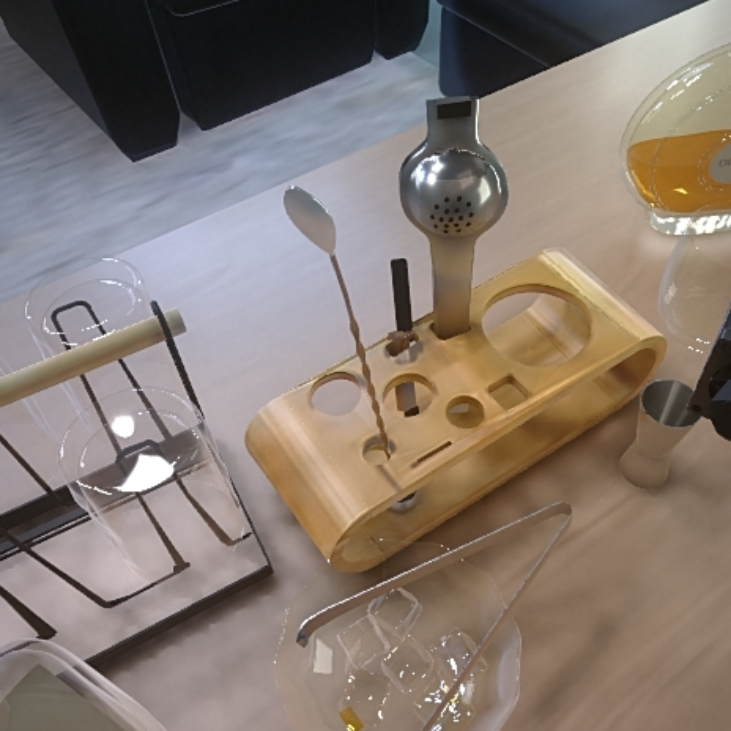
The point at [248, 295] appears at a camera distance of 62.5 centimeters.
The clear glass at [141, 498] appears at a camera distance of 30.6 centimeters.
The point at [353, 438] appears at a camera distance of 43.3 centimeters.
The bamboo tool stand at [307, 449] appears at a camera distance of 42.8 centimeters.
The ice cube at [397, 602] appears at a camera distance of 40.3 centimeters.
